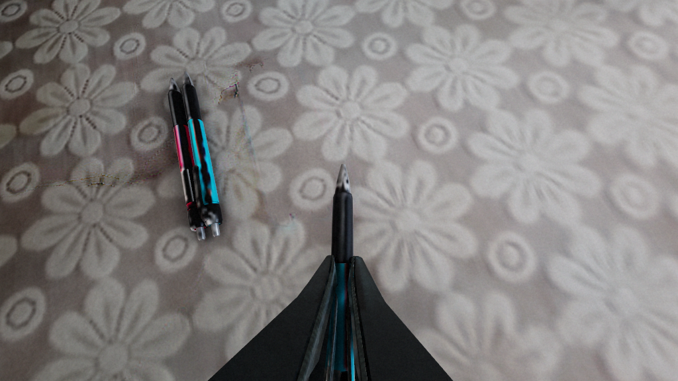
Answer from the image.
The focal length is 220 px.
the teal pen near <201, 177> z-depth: 15 cm
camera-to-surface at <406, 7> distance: 20 cm
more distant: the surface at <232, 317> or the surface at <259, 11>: the surface at <259, 11>
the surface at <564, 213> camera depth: 15 cm
